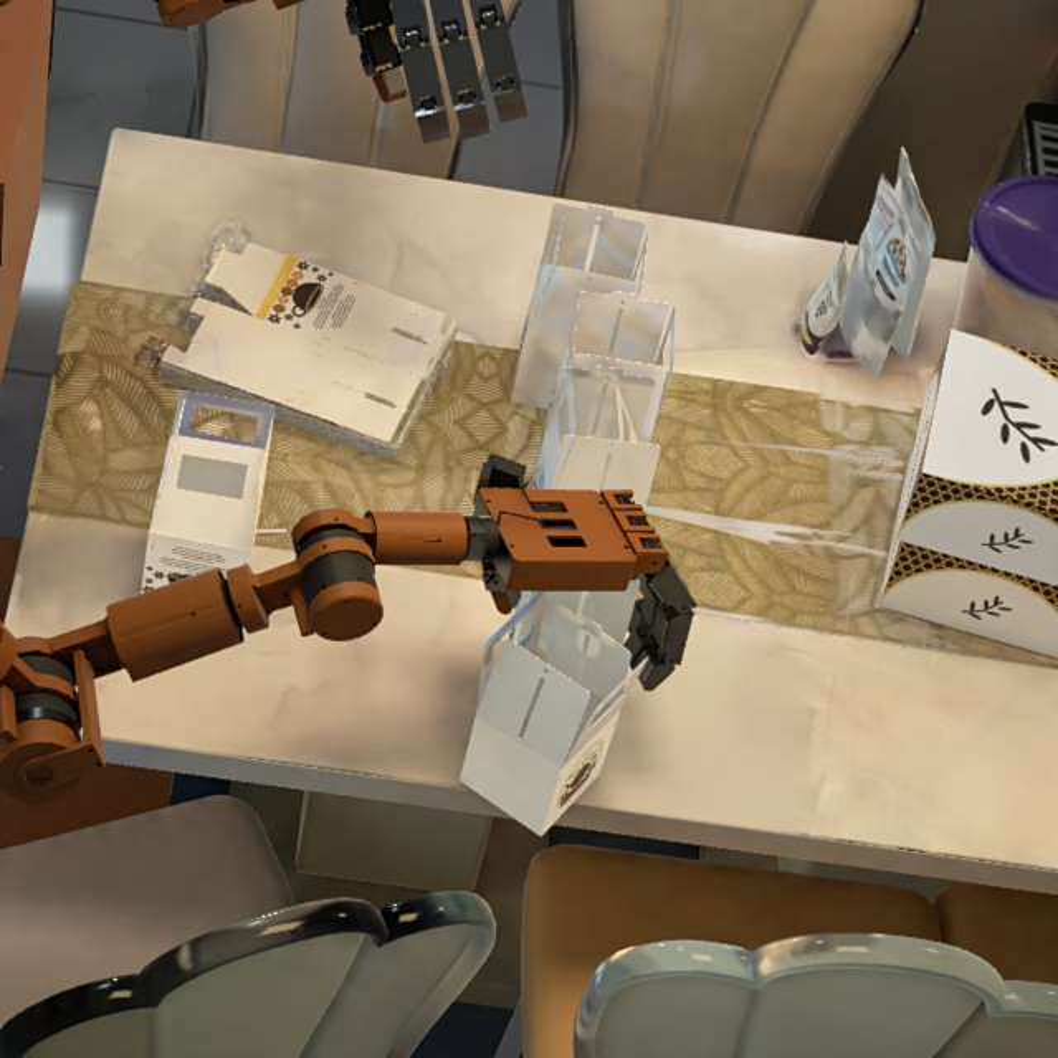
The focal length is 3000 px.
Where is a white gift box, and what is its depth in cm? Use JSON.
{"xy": [200, 470], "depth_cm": 300.6}
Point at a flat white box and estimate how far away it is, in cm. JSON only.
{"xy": [305, 349], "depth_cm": 323.5}
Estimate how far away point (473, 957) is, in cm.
265.2
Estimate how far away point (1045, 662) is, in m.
3.162
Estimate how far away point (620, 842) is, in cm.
380.5
